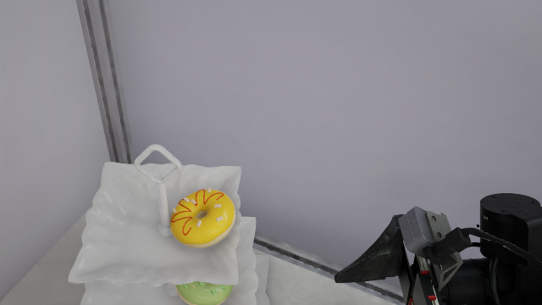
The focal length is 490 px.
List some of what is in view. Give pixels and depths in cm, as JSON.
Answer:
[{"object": "yellow donut", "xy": [202, 230], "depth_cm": 47.3}]

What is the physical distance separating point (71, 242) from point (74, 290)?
88mm

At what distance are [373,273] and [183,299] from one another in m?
0.227

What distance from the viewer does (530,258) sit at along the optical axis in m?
0.424

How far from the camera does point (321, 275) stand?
0.763 meters

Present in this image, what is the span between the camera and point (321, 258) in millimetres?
827

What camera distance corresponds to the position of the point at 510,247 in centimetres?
42.6

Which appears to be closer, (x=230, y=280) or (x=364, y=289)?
(x=230, y=280)

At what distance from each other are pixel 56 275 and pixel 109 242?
0.308 metres

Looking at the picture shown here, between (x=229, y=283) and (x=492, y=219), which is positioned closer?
(x=229, y=283)

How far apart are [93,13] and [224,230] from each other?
365 millimetres

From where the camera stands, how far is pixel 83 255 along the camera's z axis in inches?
18.05

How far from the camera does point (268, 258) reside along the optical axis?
0.779 m

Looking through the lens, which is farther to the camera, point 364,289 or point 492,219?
point 364,289

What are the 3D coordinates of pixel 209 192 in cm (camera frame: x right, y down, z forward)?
(-6.3, 4.1, 50.6)

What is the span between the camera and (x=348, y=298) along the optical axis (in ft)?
2.419

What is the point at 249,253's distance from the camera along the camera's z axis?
0.611m

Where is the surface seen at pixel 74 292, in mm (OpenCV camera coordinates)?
(-284, 203, 714)
